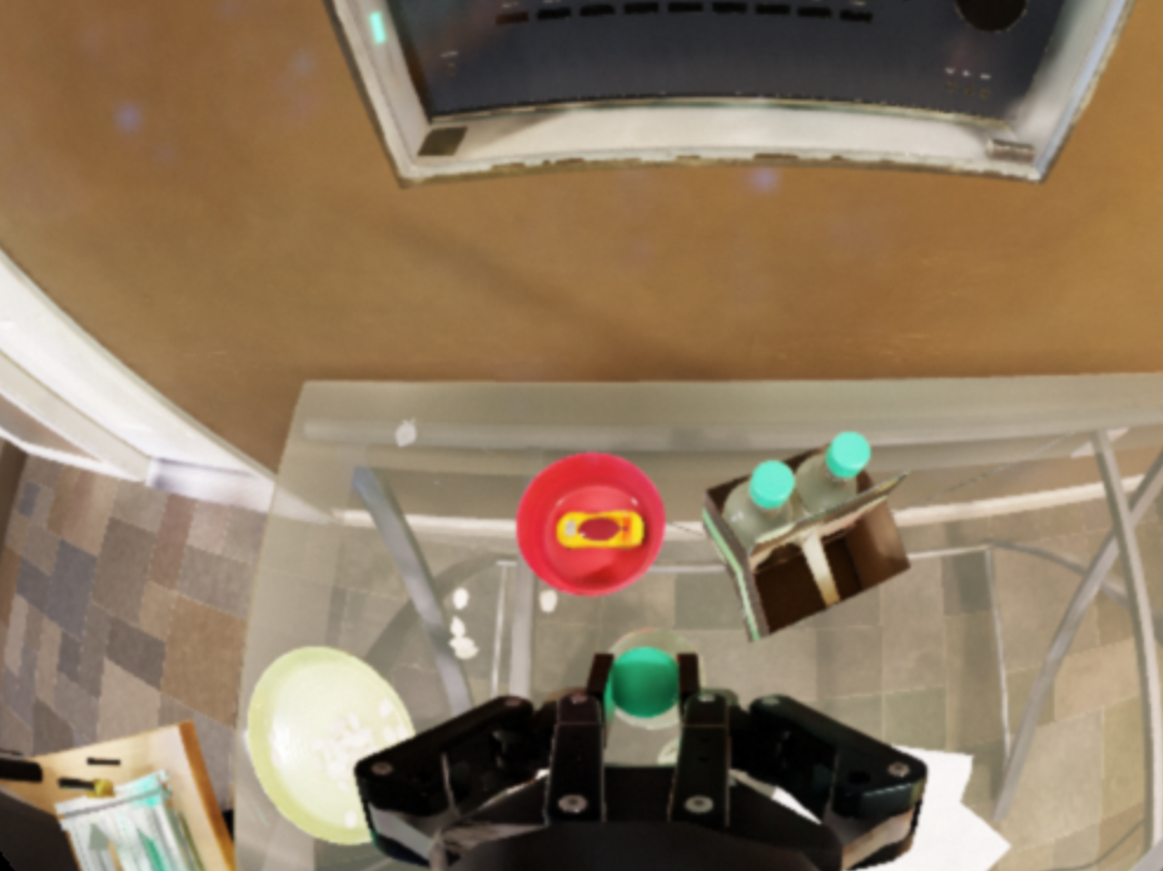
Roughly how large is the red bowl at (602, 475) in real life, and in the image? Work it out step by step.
Real size ≈ 12.1 cm
Opposite edges: (517, 525), (664, 525)
Apparent size = 664 − 517 = 147 px
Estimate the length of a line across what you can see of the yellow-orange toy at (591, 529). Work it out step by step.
Real size ≈ 7.3 cm
Opposite edges: (556, 529), (641, 529)
Apparent size = 641 − 556 = 85 px
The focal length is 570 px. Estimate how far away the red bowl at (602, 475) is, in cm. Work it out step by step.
Distance = focal length × real size / apparent size = 570 × 12.1 / 147 = 46.9 cm
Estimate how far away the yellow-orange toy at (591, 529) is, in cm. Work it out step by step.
Distance = focal length × real size / apparent size = 570 × 7.3 / 85 = 49.0 cm
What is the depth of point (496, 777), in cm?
12.6
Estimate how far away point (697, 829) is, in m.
0.06
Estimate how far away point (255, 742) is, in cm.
34.6
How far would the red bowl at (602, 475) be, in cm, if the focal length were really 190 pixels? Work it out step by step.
Distance = focal length × real size / apparent size = 190 × 12.1 / 147 = 15.6 cm
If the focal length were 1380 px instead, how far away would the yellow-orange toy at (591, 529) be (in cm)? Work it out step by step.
Distance = focal length × real size / apparent size = 1380 × 7.3 / 85 = 118.5 cm
